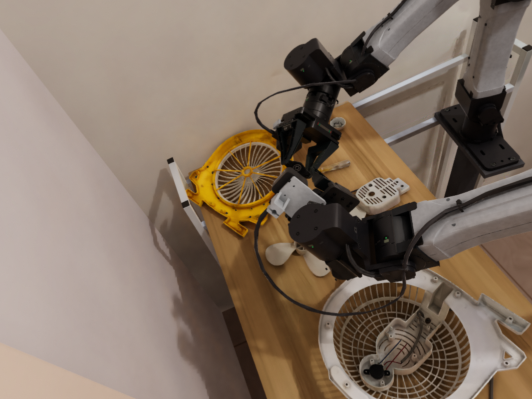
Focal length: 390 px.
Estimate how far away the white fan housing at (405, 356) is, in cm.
59.5
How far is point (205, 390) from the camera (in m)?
0.97
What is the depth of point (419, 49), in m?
1.04
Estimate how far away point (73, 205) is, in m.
0.68
